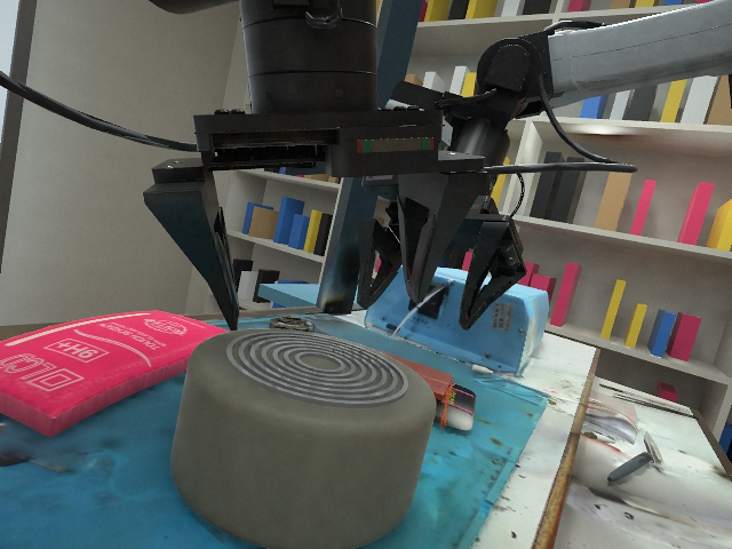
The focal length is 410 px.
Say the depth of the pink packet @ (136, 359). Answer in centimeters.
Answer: 26.1 centimetres
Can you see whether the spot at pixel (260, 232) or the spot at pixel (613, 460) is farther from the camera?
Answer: the spot at pixel (260, 232)
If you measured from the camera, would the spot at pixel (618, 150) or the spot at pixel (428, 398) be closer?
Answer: the spot at pixel (428, 398)
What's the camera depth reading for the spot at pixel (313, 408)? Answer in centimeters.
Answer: 16.2 centimetres
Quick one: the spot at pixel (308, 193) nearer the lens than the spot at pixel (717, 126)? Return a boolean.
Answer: false
